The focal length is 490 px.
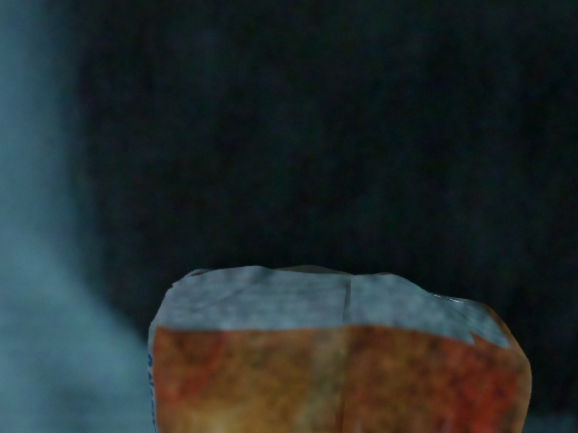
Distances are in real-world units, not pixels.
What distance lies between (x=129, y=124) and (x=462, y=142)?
55 millimetres

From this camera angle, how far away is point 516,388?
0.062 metres

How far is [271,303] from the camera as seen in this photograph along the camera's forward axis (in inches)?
2.81

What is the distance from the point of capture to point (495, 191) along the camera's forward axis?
8.2cm

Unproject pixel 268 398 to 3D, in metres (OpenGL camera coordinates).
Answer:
(-0.003, -0.024, -0.065)

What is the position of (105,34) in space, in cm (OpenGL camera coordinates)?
(-2.8, 2.8, -7.9)

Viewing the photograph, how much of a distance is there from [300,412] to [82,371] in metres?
0.057

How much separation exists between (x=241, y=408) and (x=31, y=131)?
0.057 m

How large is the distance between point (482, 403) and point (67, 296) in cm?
7.5

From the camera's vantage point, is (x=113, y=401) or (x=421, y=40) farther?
(x=113, y=401)

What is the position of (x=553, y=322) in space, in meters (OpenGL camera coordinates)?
(0.050, -0.020, -0.089)

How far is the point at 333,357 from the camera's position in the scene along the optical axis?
0.066m

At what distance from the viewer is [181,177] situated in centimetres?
8.6

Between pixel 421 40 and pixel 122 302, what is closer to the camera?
pixel 421 40

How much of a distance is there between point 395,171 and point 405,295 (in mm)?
24

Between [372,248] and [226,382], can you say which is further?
[372,248]

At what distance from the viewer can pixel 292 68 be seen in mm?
78

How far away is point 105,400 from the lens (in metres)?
0.104

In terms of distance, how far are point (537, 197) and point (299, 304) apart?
0.149 feet

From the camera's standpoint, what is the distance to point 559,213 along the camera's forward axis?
82mm

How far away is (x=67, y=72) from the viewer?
0.269ft
